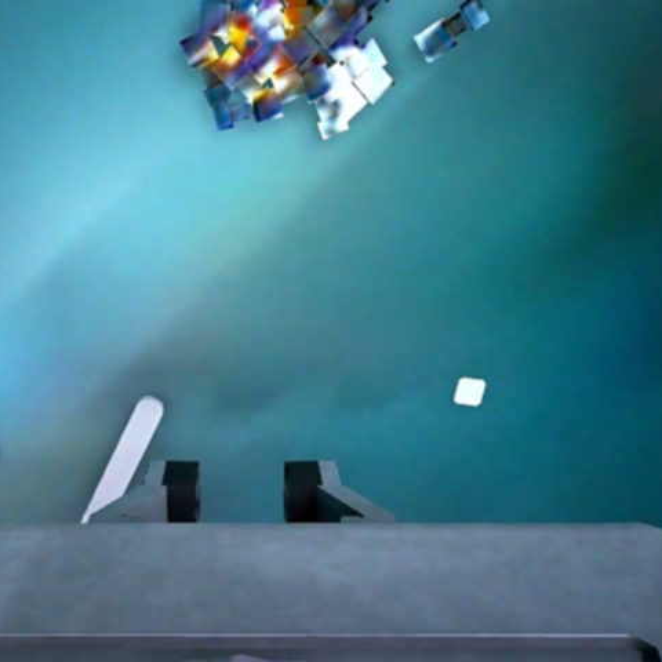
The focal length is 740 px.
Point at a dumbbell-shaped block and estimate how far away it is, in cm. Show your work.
Position in the image: (444, 32)
Edges: (420, 50), (483, 8)
Size in the image = √((483 - 420)² + (50 - 8)²) = 76 px
True size ≈ 2.1 cm
Distance = focal length × true size / size in the image = 740 × 2.1 / 76 = 20.4 cm
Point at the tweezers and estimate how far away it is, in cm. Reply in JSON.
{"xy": [142, 411], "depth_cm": 24.8}
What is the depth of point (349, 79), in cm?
21.4
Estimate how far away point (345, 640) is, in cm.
13.1
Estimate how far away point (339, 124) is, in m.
0.22
